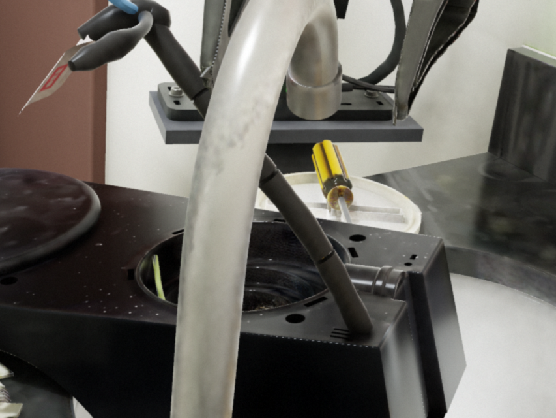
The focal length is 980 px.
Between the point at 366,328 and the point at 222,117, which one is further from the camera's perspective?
the point at 366,328

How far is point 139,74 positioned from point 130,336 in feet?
3.20

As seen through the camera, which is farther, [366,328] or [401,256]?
[401,256]

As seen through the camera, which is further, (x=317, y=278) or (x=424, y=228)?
(x=424, y=228)

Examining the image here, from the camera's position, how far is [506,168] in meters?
0.80

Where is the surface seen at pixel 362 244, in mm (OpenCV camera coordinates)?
(45, 19, 515)

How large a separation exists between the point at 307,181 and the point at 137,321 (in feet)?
0.97

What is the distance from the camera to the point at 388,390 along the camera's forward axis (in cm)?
42.5

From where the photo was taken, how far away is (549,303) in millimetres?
638

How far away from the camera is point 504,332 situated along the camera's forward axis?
66.5cm

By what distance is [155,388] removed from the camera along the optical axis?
455 millimetres

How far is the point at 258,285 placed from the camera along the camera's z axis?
54.5cm

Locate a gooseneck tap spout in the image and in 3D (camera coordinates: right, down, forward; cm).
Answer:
(300, 29), at (0.6, -5.0, 27.3)

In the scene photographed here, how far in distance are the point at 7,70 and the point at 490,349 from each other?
4.253 feet

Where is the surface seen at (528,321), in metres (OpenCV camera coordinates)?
(0.167, 0.075, 0.655)

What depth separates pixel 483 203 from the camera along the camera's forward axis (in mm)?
728

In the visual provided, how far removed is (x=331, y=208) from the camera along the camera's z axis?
67.5 cm

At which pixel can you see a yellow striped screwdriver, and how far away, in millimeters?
(324, 158), 701 millimeters

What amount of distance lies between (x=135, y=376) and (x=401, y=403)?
0.402 feet
